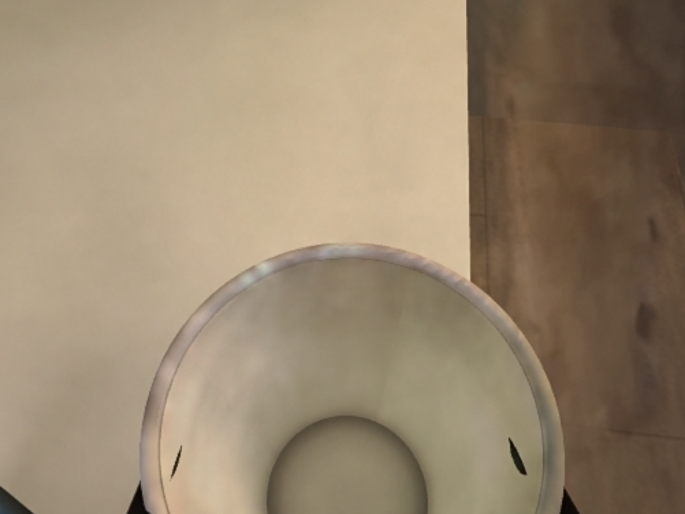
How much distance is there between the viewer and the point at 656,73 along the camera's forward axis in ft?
5.356

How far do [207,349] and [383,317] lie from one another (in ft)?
0.169

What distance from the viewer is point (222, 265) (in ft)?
1.087

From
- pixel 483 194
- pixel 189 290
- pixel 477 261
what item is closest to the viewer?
pixel 189 290

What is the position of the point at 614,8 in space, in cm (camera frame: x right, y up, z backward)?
(80.1, 73.2, -176.0)

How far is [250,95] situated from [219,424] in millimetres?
278

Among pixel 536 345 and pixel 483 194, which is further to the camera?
pixel 483 194

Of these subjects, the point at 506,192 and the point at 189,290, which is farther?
the point at 506,192

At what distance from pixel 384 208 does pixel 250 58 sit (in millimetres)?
155

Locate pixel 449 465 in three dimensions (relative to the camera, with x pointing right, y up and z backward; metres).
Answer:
(0.034, -0.066, -0.194)

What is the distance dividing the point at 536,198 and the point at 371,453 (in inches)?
50.71

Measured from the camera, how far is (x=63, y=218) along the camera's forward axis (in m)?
0.344

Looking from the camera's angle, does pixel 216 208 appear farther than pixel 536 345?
No

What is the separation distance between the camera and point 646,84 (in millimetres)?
1611

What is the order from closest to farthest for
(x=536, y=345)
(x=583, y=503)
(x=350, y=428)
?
(x=350, y=428) < (x=583, y=503) < (x=536, y=345)

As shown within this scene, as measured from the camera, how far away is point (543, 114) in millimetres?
1550

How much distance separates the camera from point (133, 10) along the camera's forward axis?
43.4 cm

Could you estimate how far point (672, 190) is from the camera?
144.0 centimetres

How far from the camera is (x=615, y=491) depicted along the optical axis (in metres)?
1.109

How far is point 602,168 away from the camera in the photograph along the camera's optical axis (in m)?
1.467

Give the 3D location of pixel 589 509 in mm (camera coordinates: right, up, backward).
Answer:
(437, -446, -1093)

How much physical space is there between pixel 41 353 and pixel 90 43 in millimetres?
234

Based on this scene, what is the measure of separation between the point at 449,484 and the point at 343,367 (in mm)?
49
